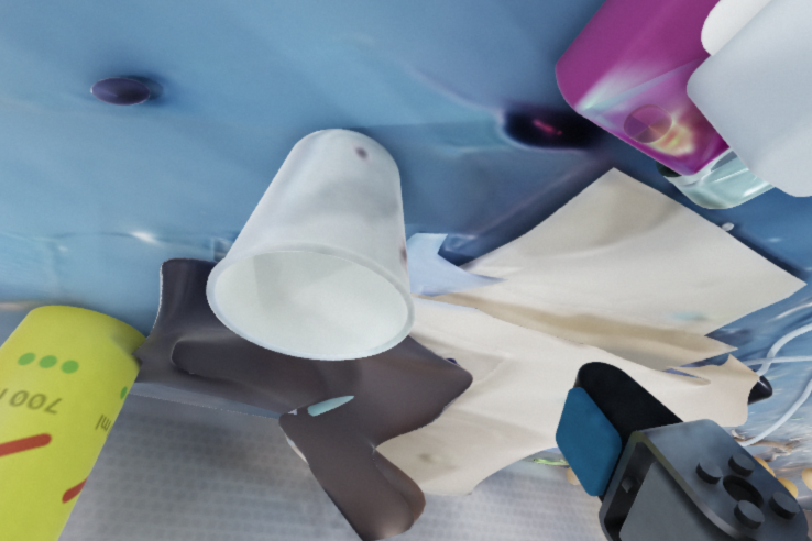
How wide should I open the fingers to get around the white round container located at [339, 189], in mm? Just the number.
65
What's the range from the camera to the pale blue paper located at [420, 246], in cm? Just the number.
22.5
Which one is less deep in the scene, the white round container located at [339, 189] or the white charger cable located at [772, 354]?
white round container
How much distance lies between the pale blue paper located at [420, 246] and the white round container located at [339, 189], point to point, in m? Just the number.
0.093
